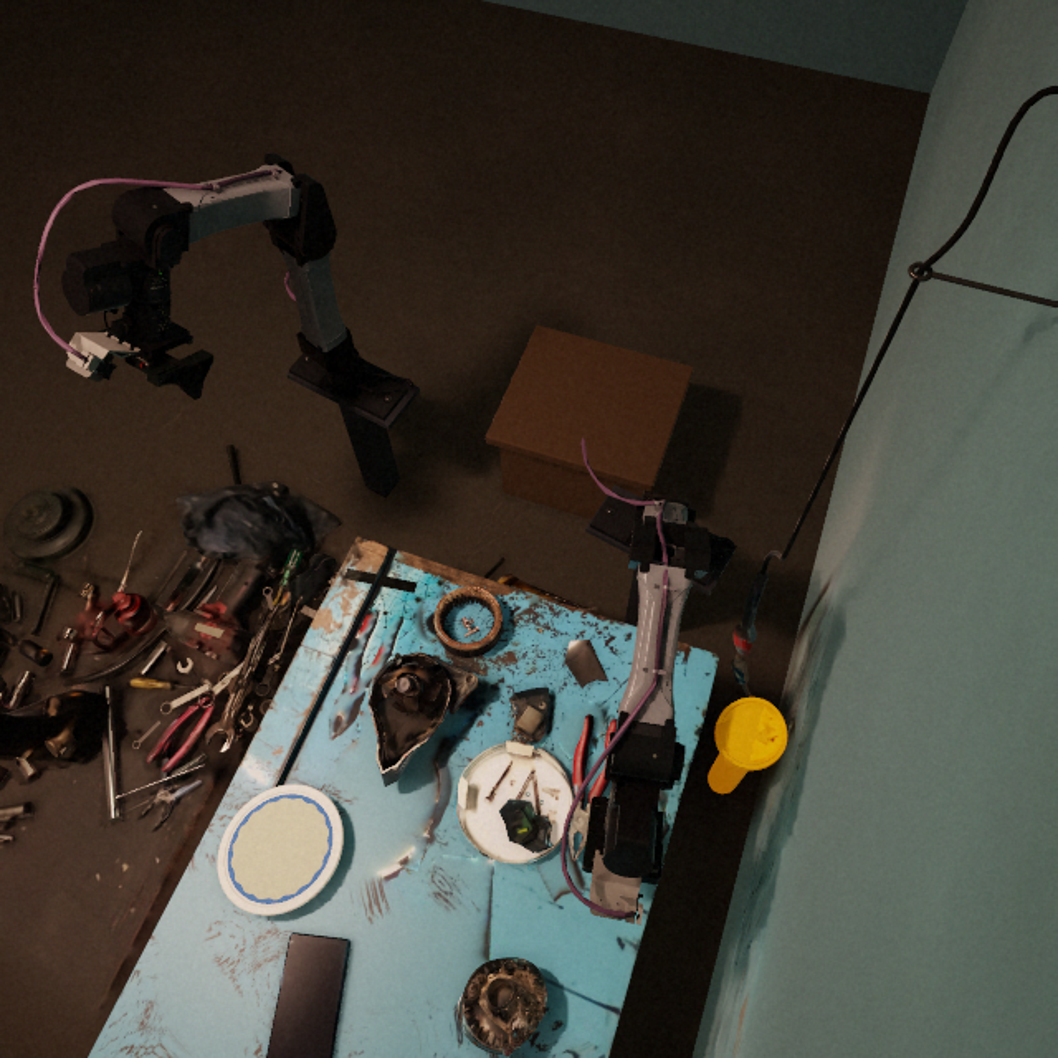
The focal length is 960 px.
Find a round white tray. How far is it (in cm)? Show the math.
Pixel: (493, 837)
Endpoints: (495, 861), (528, 745)
Apparent span = sqrt((528 - 495)**2 + (861 - 745)**2) = 121 px
Physical span ~ 16.4 cm
Distance from the camera = focal length * physical span / apparent span = 960 * 16.4 / 121 = 130.1 cm
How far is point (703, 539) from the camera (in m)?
1.135
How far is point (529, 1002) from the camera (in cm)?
120.3
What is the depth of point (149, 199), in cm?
117.1
